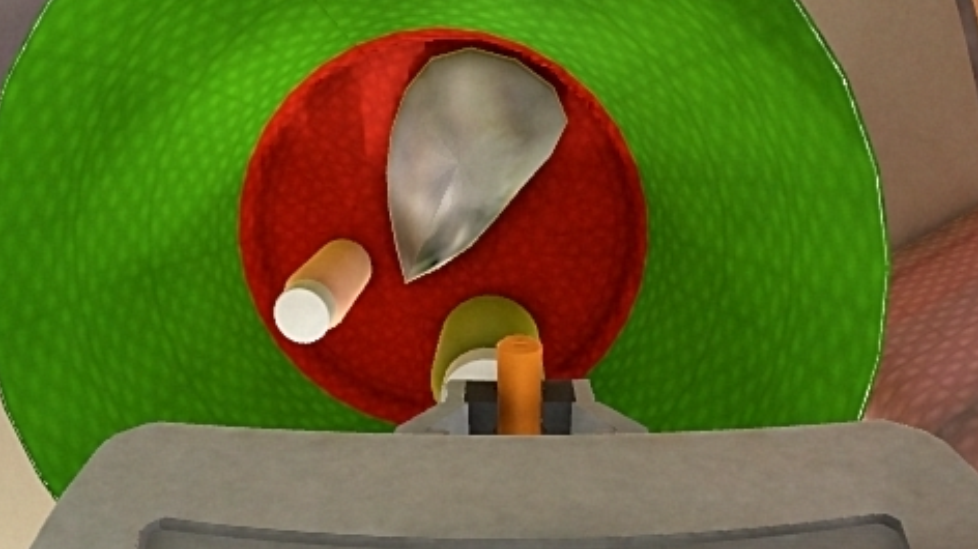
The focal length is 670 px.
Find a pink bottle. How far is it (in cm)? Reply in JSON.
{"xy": [353, 272], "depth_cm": 35.1}
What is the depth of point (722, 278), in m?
0.31
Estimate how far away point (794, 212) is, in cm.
24.7
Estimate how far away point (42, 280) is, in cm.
23.7
